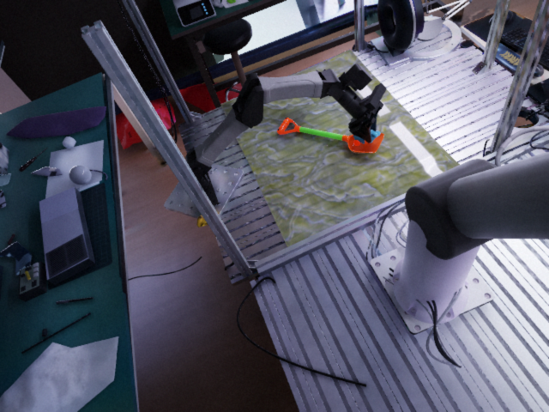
Is it more than 100 centimetres from the camera to the surface at [313, 138]?
Yes.

Estimate the camera's range to the surface at [249, 56]. (Unit: centimeters)
299 centimetres.

How far is the surface at [473, 136] from me, looking through this camera in centimeters?
129 centimetres.

